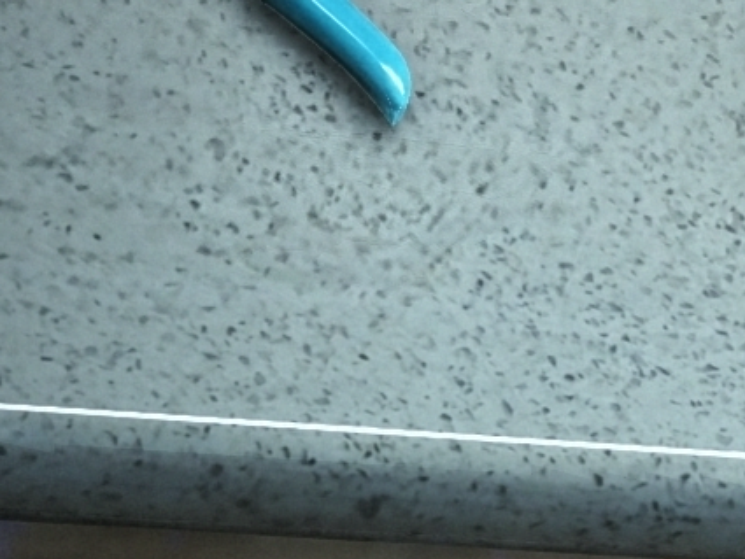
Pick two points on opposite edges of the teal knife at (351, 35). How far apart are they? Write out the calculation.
Actual size: about 1.7 cm
Endpoints: (331, 58), (367, 19)
Apparent size = sqrt((367 - 331)^2 + (58 - 19)^2) = 53 px
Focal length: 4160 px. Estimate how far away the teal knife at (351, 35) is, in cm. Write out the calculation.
Depth = focal length * actual size / apparent size = 4160 * 1.7 / 53 = 133.4 cm
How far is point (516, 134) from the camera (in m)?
1.300
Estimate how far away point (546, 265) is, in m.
1.268
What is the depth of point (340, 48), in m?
1.289
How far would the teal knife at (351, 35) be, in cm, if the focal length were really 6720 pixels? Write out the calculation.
Depth = focal length * actual size / apparent size = 6720 * 1.7 / 53 = 215.5 cm
